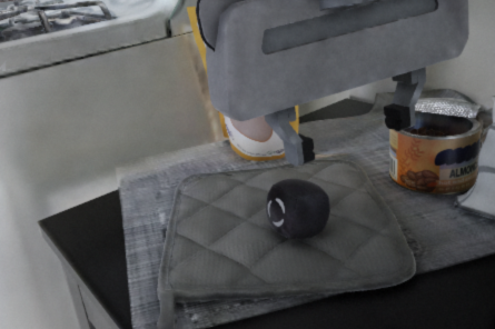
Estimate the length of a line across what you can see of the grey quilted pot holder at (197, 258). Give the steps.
Physical size ~ 21.3 cm
Edge pixels: (161, 260), (389, 207)
Size in the image = sqrt((389 - 161)**2 + (260 - 207)**2) = 234 px
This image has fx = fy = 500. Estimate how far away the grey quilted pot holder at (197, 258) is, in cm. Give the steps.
Distance = focal length * physical size / size in the image = 500 * 21.3 / 234 = 45.5 cm
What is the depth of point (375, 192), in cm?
48.4
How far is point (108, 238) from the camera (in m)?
0.49
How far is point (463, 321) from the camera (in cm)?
33.7
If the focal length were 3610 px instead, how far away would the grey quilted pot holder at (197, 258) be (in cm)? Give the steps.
Distance = focal length * physical size / size in the image = 3610 * 21.3 / 234 = 328.6 cm
